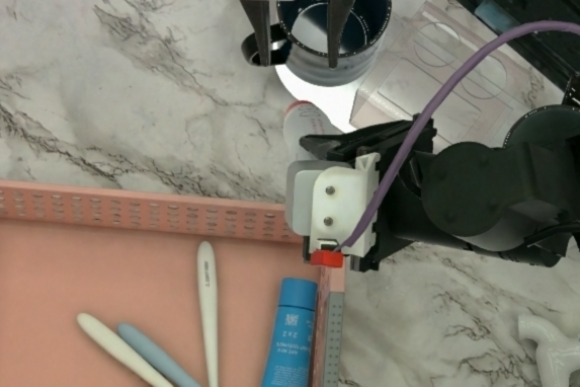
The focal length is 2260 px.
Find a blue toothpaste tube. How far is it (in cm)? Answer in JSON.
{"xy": [298, 326], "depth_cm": 174.0}
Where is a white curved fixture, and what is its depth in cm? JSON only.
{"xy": [553, 360], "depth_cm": 174.6}
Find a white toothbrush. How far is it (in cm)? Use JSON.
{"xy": [211, 333], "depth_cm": 175.7}
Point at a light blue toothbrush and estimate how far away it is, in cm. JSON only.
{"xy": [140, 345], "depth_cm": 175.1}
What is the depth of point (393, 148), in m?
1.425
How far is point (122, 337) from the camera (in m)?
1.757
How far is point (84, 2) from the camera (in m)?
1.849
